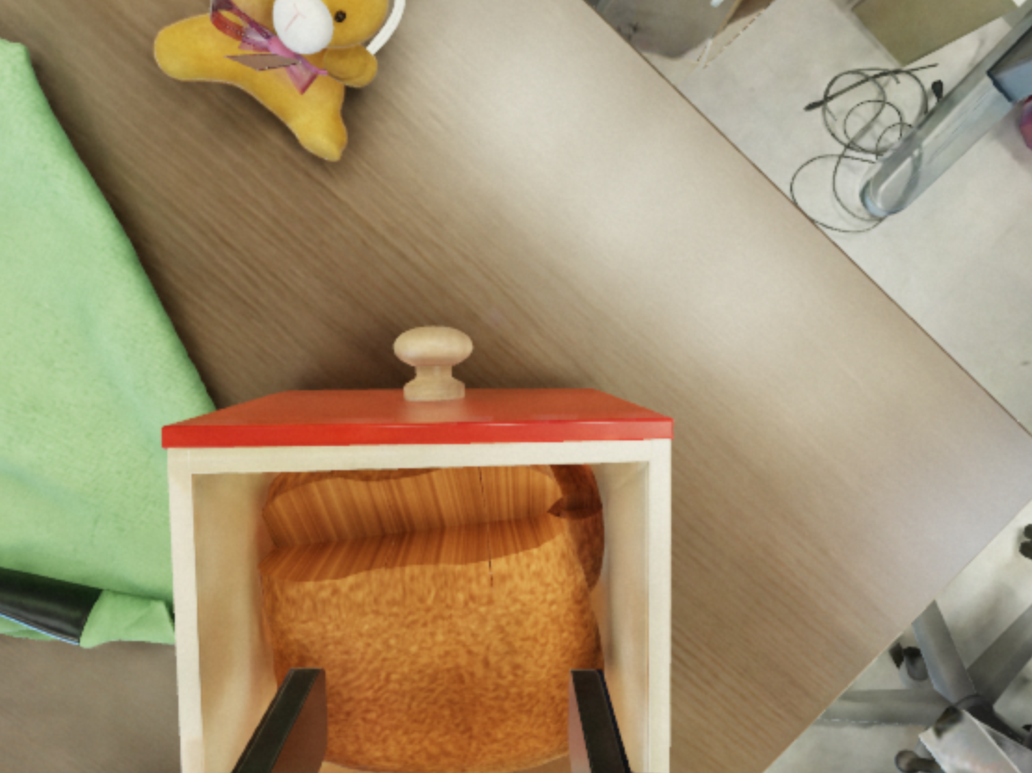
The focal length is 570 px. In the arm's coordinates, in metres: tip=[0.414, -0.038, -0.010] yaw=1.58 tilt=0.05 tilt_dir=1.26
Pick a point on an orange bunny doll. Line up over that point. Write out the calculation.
Orange bunny doll: pixel (315, 38)
Spot straight below the gripper: (450, 641)
Error right in the image ≈ -0.035 m
Error up in the image ≈ 0.162 m
Image right, in the arm's axes = (cos(yaw), sin(yaw)) = (cos(1.58), sin(1.58)) = (-0.009, 1.000)
Image up, in the arm's axes = (-sin(yaw), cos(yaw)) = (-1.000, -0.009)
Move = error right × image right + error up × image up = -0.035 × (-0.009, 1.000) + 0.162 × (-1.000, -0.009) = (-0.162, -0.036) m
Goal = tip + move = (0.414, -0.038) + (-0.162, -0.036) = (0.252, -0.074) m
Length of the move = √((-0.162)² + (-0.036)²) = 0.166 m
Lined up before moving (within 0.02 m)? 0.166 ≥ 0.02, so no
